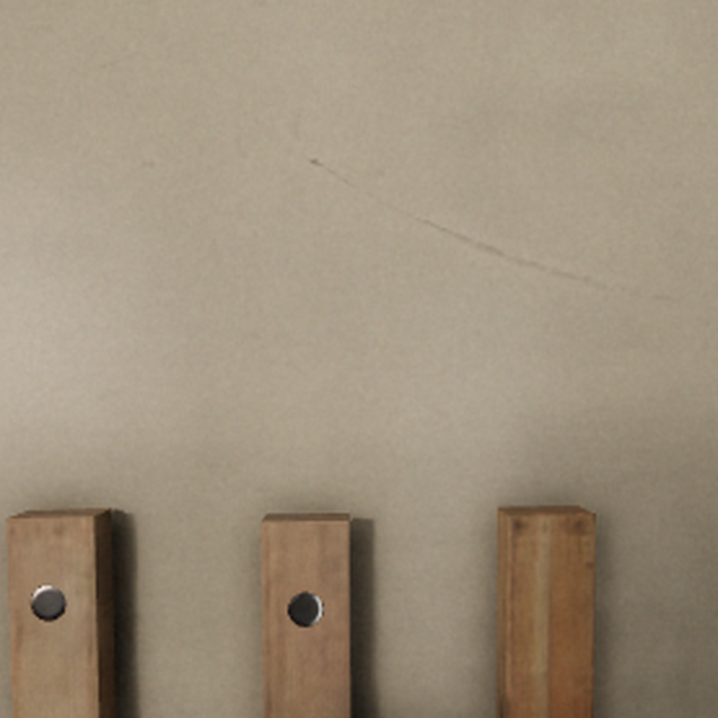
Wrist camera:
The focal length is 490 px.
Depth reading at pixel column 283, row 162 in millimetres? 108
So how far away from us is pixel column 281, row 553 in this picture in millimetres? 94
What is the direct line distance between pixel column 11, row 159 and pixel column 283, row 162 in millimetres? 56
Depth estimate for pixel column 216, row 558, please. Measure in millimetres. 100
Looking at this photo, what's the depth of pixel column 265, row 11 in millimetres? 111
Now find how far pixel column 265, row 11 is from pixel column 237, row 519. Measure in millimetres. 105
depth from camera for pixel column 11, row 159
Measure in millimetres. 106
